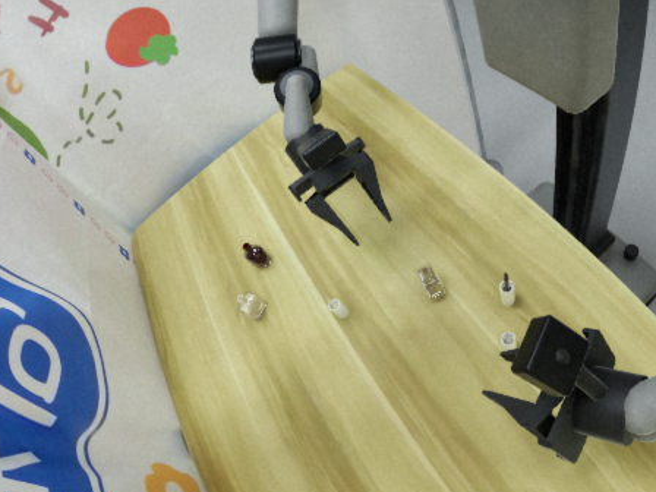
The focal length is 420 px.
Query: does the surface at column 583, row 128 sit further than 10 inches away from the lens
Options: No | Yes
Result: Yes
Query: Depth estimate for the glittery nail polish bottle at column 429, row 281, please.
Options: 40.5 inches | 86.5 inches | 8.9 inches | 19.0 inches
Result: 19.0 inches
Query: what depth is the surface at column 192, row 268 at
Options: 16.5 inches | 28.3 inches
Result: 28.3 inches
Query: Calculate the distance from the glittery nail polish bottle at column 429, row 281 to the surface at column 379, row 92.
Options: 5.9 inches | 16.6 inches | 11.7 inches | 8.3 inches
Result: 16.6 inches
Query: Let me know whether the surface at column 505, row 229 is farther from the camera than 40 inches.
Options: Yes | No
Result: No
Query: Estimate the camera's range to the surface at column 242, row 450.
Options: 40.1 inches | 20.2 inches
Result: 20.2 inches
